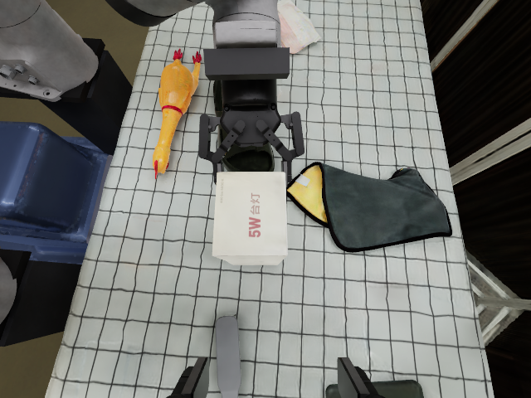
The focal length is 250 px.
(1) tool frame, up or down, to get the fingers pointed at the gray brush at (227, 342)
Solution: Down.
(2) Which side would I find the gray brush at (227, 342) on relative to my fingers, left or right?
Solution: Left.
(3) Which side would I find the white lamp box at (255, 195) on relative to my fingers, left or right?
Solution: Left.
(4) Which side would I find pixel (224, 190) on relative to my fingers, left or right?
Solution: Left.
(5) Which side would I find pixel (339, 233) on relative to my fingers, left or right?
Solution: Right.
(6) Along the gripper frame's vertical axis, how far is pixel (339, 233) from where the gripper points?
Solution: Up by 2.8 inches.
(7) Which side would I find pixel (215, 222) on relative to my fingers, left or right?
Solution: Left.
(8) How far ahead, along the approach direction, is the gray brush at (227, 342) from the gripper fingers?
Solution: Around 9.0 inches.
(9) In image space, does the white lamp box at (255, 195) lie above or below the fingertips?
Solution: Above.
